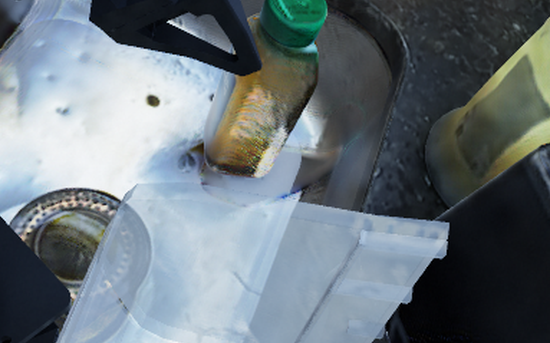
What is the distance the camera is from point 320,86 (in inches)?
19.36

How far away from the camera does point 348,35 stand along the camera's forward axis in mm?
447

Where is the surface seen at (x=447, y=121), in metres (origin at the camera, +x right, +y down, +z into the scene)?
(0.104, -0.030, 0.363)

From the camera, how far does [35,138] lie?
438 millimetres

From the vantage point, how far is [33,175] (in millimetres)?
425

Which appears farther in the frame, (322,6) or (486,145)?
(322,6)

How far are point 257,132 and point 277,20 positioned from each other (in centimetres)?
9.4

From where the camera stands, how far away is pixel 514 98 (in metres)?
0.30

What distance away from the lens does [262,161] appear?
1.480 feet

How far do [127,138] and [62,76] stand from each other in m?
0.07

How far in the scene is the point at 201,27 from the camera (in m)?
0.49

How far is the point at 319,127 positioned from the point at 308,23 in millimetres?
169

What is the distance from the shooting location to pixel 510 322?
0.759ft

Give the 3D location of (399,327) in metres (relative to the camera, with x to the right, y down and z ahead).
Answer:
(0.063, 0.079, 0.301)

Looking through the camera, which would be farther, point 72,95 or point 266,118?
point 72,95

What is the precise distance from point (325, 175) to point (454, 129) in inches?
5.86

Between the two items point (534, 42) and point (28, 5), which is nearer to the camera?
point (534, 42)
